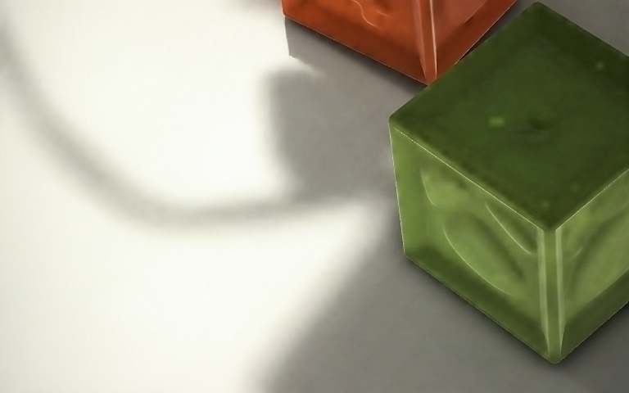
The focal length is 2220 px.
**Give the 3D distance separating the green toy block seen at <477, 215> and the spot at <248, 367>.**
7.1cm.

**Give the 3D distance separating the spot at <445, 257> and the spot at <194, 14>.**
12.3cm.

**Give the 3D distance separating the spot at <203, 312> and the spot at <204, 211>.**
3.4cm.

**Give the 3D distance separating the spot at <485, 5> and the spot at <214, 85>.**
7.9cm.

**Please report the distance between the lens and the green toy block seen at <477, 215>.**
53.5cm.

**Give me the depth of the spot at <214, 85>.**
61.9cm.

